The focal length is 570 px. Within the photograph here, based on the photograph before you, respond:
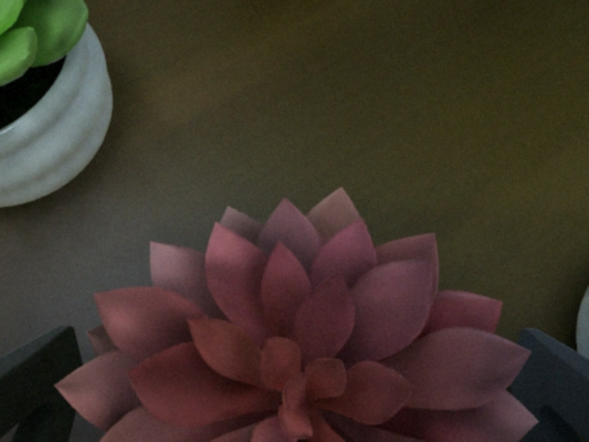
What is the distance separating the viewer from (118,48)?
18.3cm

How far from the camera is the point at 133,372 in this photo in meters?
0.075

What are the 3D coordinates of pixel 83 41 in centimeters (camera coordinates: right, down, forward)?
(-5.1, -4.4, 13.8)

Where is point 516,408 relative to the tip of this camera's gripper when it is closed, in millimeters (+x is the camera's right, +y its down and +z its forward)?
(34, 2, -28)

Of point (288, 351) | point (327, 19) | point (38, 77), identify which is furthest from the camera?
point (327, 19)

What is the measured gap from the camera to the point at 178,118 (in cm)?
17.2

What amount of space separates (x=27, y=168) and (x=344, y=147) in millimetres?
85

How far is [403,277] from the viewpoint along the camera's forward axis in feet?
0.277

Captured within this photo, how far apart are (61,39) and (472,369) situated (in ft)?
0.349

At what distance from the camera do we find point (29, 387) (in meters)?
0.096

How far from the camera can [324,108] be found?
17.3 cm

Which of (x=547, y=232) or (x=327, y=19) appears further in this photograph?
(x=327, y=19)

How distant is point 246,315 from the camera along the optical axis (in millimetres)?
91

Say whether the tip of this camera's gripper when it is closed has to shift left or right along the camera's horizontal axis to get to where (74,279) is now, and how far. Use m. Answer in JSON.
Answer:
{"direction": "left", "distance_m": 0.059}

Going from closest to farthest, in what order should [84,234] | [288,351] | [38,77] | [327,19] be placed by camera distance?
[288,351]
[38,77]
[84,234]
[327,19]

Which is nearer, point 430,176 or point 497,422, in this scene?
point 497,422

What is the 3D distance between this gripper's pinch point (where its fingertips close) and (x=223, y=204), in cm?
5.7

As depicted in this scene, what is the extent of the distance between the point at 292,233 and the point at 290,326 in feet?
0.049

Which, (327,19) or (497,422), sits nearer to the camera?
(497,422)

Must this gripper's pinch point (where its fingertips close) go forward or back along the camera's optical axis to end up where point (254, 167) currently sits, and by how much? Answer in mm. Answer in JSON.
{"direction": "forward", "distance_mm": 48}

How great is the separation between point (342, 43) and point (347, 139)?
1.40 inches

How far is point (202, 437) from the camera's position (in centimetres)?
8.4

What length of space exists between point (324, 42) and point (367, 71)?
0.018 m

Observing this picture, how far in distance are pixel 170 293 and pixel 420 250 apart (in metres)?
0.040

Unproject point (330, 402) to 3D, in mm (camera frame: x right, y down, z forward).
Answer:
(6, 28, 87)

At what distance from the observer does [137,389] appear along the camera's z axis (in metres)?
0.075

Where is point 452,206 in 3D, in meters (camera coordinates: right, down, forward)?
(0.044, -0.004, 0.159)
